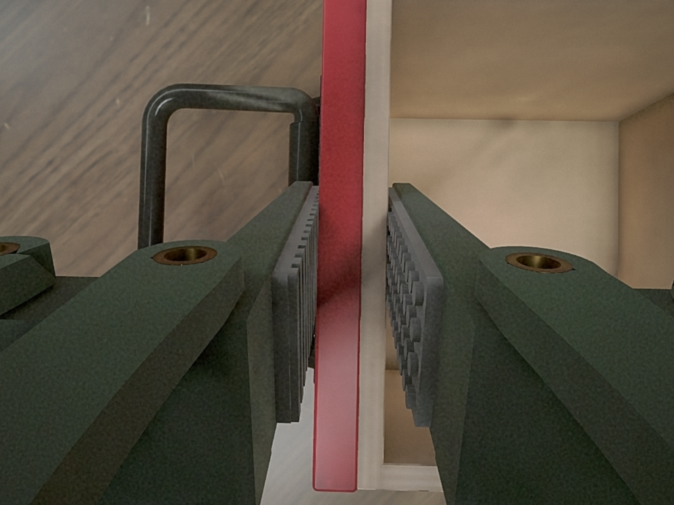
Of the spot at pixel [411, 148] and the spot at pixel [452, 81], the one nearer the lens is the spot at pixel [452, 81].
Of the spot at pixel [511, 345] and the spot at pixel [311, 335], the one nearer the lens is the spot at pixel [511, 345].
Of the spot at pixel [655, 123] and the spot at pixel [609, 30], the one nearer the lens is the spot at pixel [609, 30].
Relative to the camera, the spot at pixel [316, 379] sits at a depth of 9.7 centimeters.
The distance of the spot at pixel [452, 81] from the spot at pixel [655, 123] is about 7.8 centimeters.
